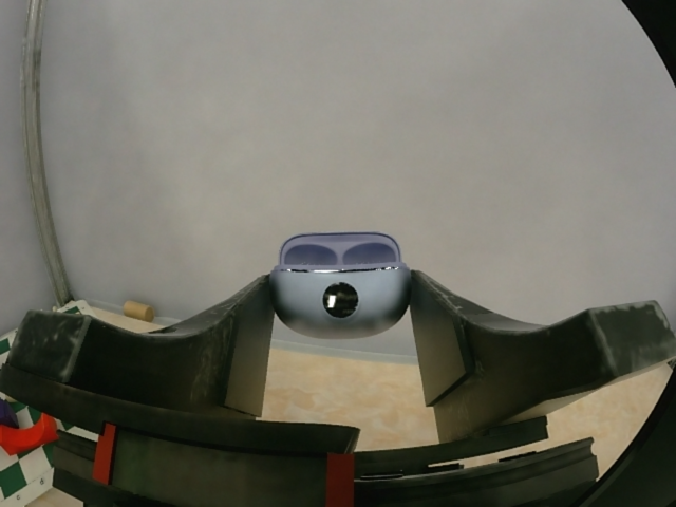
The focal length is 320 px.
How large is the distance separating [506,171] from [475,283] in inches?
5.70

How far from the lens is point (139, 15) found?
290 millimetres

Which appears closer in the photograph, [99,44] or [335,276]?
[335,276]

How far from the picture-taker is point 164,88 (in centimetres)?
33.0

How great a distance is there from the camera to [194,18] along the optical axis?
292mm

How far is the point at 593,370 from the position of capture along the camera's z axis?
0.035m

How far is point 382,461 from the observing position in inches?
2.72

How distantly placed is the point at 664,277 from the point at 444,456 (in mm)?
582

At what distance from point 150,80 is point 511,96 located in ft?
1.429

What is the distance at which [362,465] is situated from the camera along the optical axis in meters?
0.069

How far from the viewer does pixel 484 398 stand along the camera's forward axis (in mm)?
72

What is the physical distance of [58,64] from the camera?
318 mm

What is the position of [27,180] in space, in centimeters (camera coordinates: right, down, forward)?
(-54.0, -12.8, 37.2)

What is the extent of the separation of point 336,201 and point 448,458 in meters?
0.321

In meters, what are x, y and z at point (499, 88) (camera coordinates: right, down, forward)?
(0.176, -0.180, 0.293)

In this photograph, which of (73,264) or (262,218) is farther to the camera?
(73,264)

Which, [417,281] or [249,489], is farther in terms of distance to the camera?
[417,281]

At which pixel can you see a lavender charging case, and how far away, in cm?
(346,302), 13.2 cm
